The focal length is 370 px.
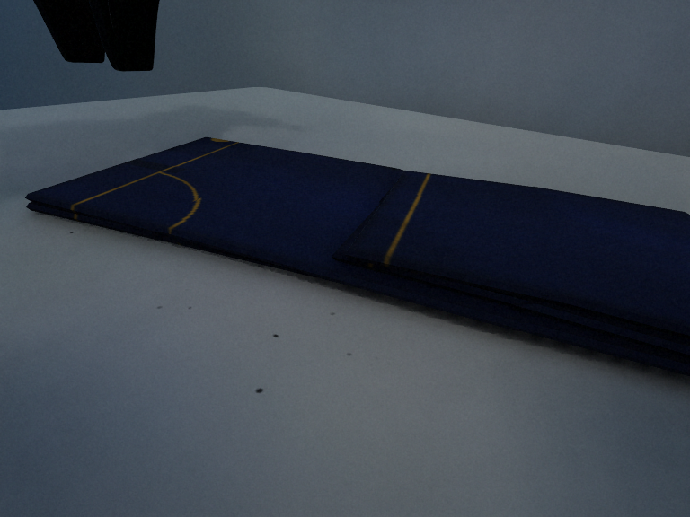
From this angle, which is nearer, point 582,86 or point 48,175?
point 48,175

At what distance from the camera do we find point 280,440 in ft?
0.296

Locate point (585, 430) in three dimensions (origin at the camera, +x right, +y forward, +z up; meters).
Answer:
(0.064, 0.098, -0.046)

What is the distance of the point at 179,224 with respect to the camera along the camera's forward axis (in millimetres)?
163

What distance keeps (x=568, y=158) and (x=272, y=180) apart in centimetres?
28.7

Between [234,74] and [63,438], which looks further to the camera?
[234,74]

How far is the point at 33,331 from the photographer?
11.6 cm

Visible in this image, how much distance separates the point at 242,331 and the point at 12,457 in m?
0.060

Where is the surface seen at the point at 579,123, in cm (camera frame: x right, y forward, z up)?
(27.5, 43.0, 15.8)

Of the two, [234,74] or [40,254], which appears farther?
[234,74]

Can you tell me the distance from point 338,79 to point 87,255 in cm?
51.0

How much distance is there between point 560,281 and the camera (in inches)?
4.91

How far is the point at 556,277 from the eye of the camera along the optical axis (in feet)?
0.415

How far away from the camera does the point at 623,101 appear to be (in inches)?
15.80

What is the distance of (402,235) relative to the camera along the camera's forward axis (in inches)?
5.86

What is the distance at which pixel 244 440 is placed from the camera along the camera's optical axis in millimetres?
89

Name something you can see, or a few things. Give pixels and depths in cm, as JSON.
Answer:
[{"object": "folded navy blue cloth", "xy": [534, 267], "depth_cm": 13.2}]

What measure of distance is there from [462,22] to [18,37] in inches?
50.06
